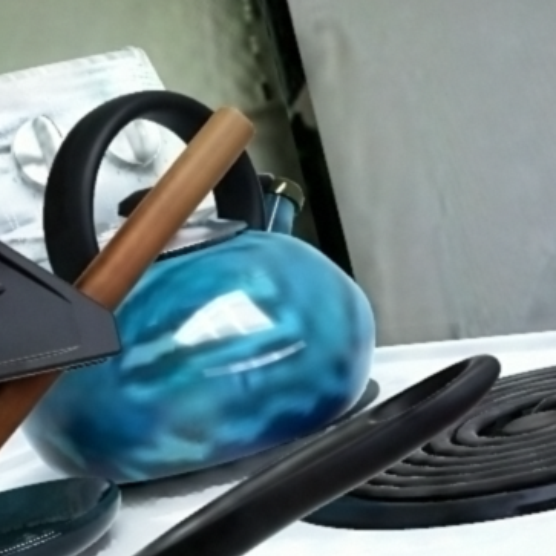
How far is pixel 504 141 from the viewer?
114.2 centimetres

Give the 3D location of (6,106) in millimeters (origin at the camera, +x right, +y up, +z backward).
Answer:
(-180, 114, -978)

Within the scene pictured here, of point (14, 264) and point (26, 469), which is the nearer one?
point (14, 264)

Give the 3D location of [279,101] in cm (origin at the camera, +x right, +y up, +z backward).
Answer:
(0.1, 16.4, -138.2)

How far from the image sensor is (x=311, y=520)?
628 mm

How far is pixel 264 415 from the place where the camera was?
0.729 metres

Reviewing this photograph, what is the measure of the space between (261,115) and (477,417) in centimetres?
70.0

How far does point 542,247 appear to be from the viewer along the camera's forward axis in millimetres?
1141

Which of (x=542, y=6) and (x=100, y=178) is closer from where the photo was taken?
(x=100, y=178)

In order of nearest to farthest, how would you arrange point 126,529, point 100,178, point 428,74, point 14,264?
point 14,264 → point 126,529 → point 100,178 → point 428,74

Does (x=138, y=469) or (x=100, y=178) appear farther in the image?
(x=100, y=178)

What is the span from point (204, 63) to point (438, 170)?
0.256 meters

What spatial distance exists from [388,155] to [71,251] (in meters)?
0.529

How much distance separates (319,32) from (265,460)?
560 millimetres

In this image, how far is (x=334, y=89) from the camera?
1245mm

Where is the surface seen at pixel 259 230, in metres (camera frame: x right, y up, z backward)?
(-0.011, 0.027, -0.849)

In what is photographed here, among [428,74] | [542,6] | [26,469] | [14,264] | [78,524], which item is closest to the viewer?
[14,264]

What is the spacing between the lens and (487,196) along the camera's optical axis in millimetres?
1165

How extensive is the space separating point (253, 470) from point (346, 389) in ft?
0.211

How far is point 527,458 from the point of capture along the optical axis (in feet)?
2.006

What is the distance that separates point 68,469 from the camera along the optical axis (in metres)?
0.761

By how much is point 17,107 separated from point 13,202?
7.4 centimetres

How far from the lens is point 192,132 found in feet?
2.729
